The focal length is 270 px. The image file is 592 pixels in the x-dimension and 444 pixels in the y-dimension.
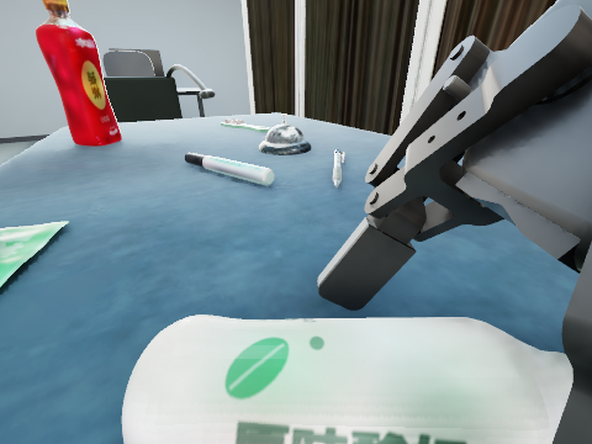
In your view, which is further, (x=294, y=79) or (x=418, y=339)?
(x=294, y=79)

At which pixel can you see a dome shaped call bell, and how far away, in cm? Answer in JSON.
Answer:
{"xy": [286, 142], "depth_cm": 40.6}

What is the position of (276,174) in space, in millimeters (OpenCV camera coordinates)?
(-23, -56, 322)

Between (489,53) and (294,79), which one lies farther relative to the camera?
(294,79)

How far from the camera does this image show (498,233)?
0.635 ft

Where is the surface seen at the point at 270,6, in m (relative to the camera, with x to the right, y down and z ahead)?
(-0.103, -0.868, 1.091)

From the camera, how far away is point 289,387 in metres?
0.062

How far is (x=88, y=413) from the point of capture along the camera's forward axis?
0.092 meters

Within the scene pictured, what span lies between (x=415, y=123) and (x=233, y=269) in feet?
0.396

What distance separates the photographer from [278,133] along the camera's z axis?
0.406 metres

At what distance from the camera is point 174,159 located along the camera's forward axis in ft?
1.272

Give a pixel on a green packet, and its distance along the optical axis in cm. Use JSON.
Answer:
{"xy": [1, 254], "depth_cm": 16.9}

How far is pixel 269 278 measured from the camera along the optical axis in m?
0.154

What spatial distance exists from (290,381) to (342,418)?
0.53 inches

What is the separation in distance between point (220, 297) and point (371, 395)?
0.098 metres

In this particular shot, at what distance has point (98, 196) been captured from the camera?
26.6 cm

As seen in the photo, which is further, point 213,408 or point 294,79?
point 294,79

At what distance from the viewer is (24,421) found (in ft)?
0.297

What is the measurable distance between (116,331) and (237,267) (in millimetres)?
65

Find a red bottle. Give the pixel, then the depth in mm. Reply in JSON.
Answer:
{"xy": [88, 110], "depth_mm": 446}
